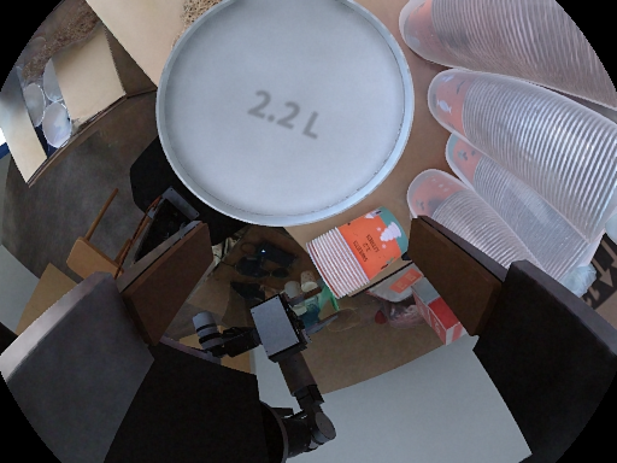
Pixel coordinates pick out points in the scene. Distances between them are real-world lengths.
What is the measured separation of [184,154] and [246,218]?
0.053 metres

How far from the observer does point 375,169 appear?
13.6 cm

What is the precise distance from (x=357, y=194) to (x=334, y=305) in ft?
5.398

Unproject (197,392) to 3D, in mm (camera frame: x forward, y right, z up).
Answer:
(263, -167, -241)

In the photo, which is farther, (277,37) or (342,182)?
(342,182)

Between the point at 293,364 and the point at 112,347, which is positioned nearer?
the point at 112,347

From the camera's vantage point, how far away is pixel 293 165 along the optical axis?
0.418ft

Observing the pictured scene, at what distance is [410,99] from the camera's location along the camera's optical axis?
10.2cm

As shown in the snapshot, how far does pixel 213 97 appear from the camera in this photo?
95mm

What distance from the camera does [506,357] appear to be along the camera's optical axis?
31 millimetres

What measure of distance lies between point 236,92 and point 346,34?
0.061 m

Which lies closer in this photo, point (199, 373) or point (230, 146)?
point (230, 146)

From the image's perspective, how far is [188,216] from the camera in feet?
2.865

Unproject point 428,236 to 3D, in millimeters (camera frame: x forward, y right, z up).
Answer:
(67, 38, -2)

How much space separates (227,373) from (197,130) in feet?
1.288

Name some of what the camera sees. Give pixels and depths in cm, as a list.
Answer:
- cardboard box [105, 65]: 34.7 cm

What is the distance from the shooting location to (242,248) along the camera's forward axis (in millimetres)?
875

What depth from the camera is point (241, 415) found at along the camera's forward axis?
0.989ft
